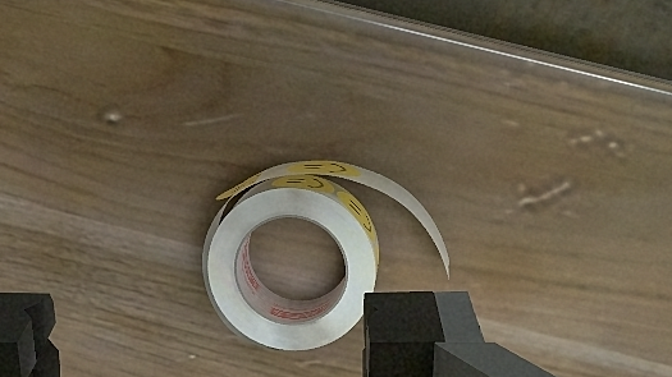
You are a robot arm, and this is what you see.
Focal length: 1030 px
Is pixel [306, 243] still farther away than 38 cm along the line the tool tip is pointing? nope
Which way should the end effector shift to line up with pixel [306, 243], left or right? right
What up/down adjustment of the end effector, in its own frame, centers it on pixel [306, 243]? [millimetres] 97 mm down
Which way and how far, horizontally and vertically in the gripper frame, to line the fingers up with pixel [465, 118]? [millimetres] 73 mm to the right / 44 mm down
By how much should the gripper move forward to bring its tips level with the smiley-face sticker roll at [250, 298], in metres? about 0.230 m
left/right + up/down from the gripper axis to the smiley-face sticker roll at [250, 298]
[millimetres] 12 mm to the left / 110 mm down
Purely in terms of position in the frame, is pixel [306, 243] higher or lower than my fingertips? higher
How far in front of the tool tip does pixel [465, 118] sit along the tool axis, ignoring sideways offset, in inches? about 10.0 in
